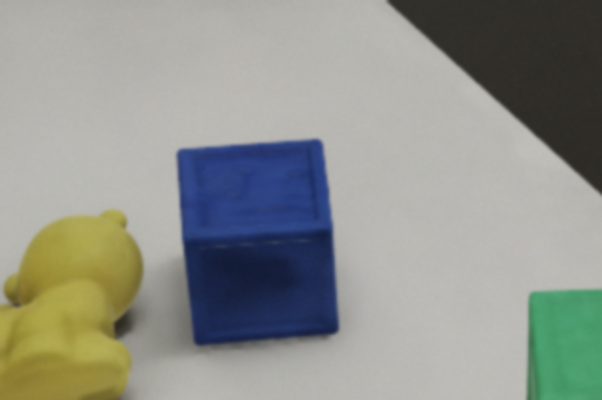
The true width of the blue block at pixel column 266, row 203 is 0.05 metres.
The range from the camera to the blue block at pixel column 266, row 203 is 0.94 metres.
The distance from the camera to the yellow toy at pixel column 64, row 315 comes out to 0.92 metres.
